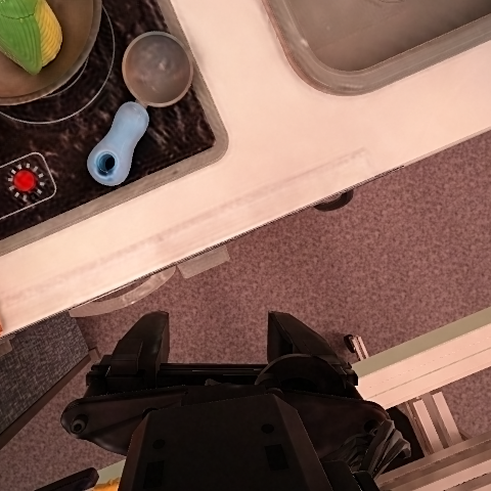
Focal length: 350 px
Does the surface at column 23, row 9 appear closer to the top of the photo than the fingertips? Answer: Yes.
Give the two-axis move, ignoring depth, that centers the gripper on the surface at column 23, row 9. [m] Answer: 0.094 m to the left, then 0.155 m up.
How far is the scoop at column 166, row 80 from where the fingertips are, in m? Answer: Approx. 0.145 m.
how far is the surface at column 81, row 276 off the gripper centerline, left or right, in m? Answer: 0.080 m to the left.
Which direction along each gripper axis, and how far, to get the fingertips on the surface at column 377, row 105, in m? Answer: 0.096 m to the right, then 0.118 m up, then 0.054 m forward.
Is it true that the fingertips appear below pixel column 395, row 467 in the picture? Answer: No.
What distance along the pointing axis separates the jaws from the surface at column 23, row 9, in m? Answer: Approx. 0.021 m.
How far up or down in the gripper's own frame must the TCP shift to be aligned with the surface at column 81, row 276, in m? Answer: 0.018 m up.
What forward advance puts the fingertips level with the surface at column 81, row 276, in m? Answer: Approx. 0.041 m.
